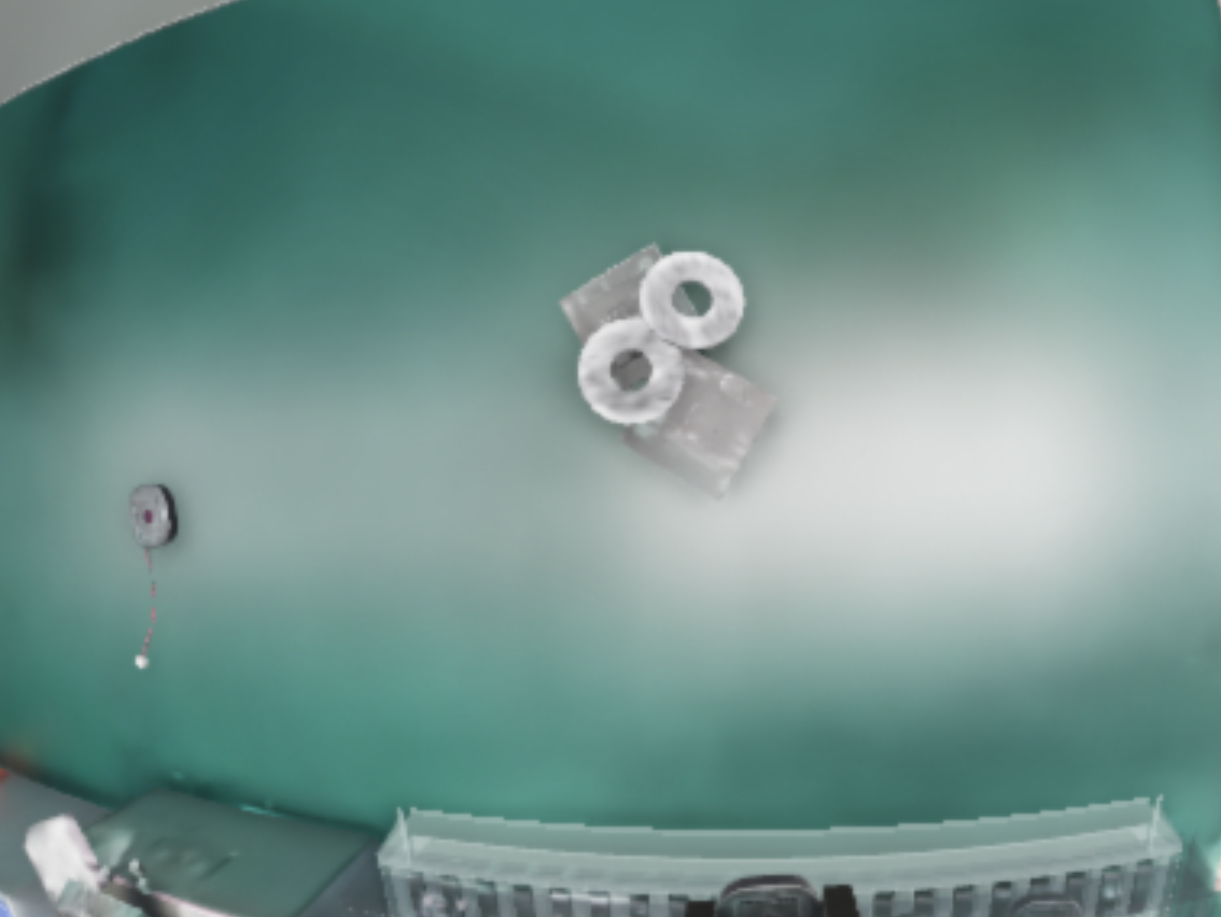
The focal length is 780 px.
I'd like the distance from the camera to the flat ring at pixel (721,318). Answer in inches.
Somewhere near 9.8 in.
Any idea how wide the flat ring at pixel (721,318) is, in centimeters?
Best guess: 3.3 cm.
